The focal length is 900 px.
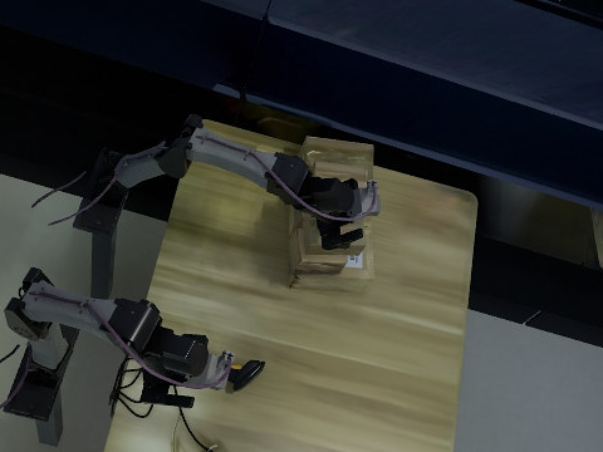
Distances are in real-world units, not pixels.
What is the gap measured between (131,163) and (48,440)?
97.8cm

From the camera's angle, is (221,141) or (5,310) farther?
(221,141)

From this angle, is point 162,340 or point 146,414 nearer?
point 162,340

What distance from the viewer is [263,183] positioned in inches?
72.05

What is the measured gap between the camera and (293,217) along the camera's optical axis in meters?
2.243

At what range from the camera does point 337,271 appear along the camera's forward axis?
2138 millimetres

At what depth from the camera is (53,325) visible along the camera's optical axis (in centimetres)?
171.8

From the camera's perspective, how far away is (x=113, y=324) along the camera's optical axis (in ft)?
4.955

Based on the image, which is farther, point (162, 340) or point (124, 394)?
point (124, 394)

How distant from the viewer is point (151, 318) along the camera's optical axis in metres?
1.523

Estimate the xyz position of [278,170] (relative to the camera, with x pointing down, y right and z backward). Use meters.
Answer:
(-0.112, -0.047, -1.812)

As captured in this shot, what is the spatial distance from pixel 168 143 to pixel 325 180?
1.156ft

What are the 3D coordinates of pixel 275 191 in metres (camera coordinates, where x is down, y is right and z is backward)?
(-0.070, -0.052, -1.825)

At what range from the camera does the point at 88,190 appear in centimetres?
220.9

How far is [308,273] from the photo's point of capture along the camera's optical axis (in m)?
2.125

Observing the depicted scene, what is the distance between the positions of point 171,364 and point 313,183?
19.60 inches

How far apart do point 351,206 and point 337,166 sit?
39.5 cm
